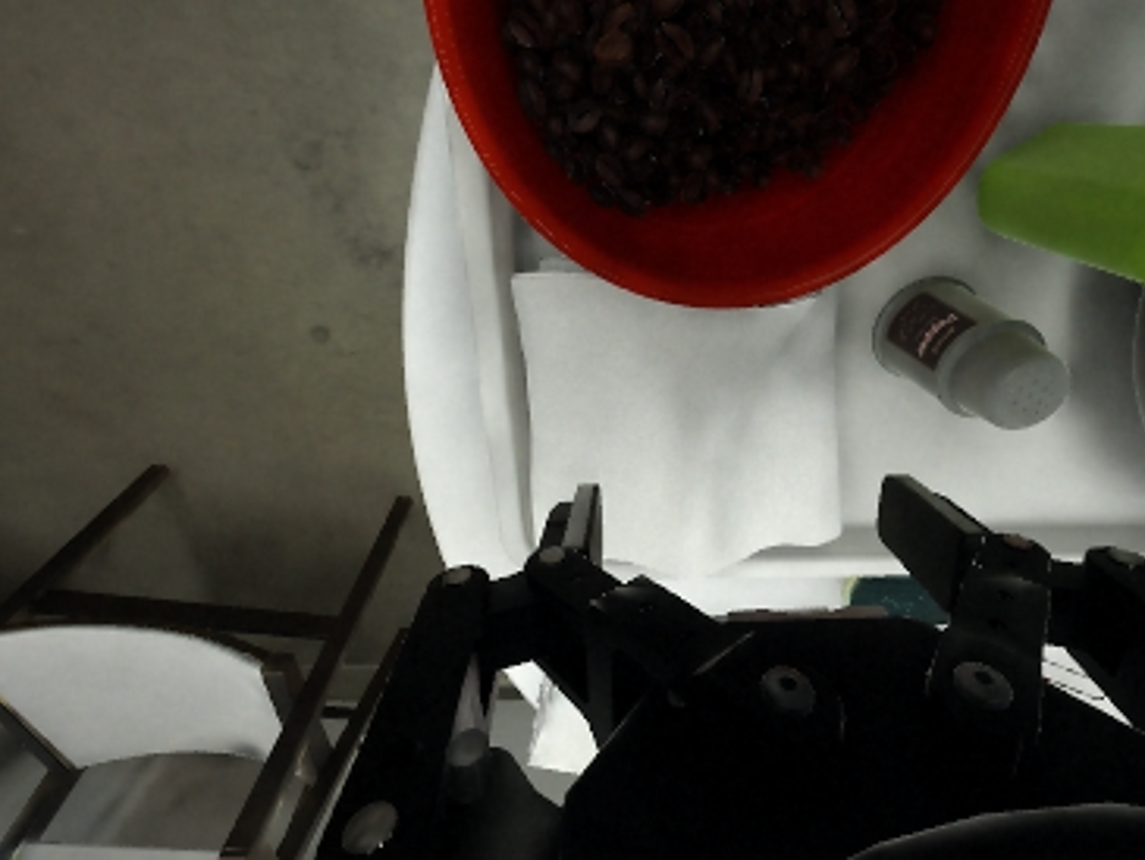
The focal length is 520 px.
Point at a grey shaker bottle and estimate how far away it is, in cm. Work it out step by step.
Pixel: (961, 340)
Opposite edges: (887, 302), (1056, 409)
Size in the image = √((1056 - 887)² + (409 - 302)²) = 200 px
Real size ≈ 7.6 cm
Depth = focal length × real size / size in the image = 520 × 7.6 / 200 = 19.8 cm
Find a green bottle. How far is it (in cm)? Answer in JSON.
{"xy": [1118, 208], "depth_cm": 14.9}
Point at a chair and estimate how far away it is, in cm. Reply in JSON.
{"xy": [139, 707], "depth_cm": 88.9}
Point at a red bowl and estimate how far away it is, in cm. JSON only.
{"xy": [851, 202], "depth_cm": 17.3}
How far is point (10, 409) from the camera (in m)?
1.024
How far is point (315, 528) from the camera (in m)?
1.193
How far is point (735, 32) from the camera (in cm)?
15.9
